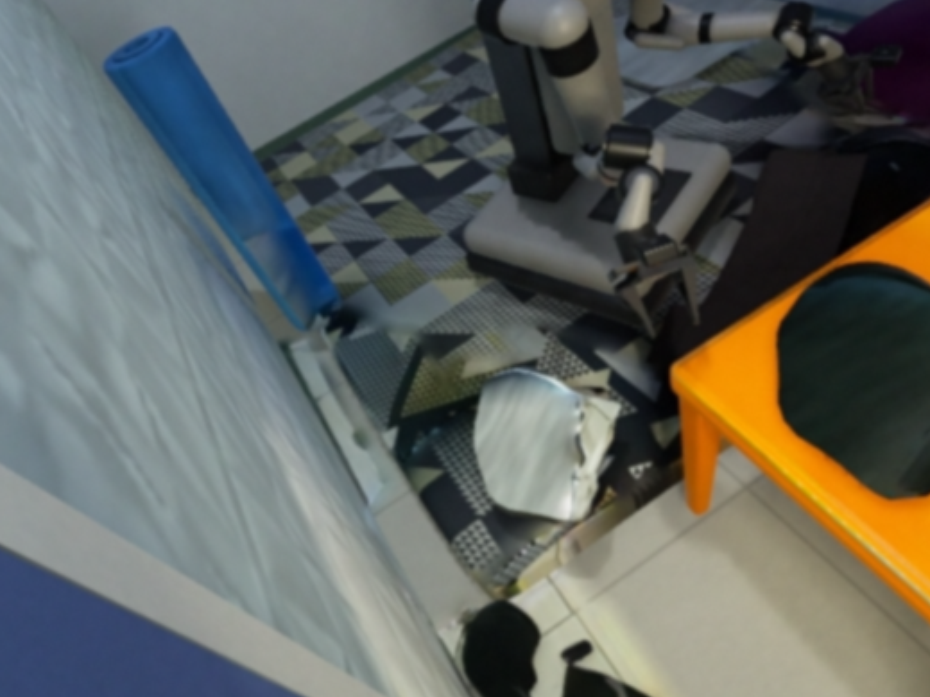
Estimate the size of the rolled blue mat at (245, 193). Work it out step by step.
Actual span ≈ 84.8 cm
Opposite edges: (131, 39), (336, 316)
Span in pixels = √((336 - 131)² + (316 - 39)²) = 345 px
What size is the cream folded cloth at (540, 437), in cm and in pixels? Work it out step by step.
Actual span ≈ 26.0 cm
Opposite edges: (522, 510), (555, 379)
Span in pixels = √((555 - 522)² + (510 - 379)²) = 135 px
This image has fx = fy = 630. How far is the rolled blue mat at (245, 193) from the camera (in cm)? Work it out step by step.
Distance from the camera = focal length · actual span / span in pixels = 630 · 84.8 / 345 = 154.9 cm
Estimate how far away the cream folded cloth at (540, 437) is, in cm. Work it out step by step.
Distance from the camera = focal length · actual span / span in pixels = 630 · 26.0 / 135 = 121.3 cm
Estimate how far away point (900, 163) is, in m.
1.362
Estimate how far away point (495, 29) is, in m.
1.079
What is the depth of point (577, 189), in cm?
150.3
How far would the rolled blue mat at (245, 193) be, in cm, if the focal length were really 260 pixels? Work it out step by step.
Distance from the camera = focal length · actual span / span in pixels = 260 · 84.8 / 345 = 63.9 cm
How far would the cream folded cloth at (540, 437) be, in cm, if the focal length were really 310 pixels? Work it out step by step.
Distance from the camera = focal length · actual span / span in pixels = 310 · 26.0 / 135 = 59.7 cm
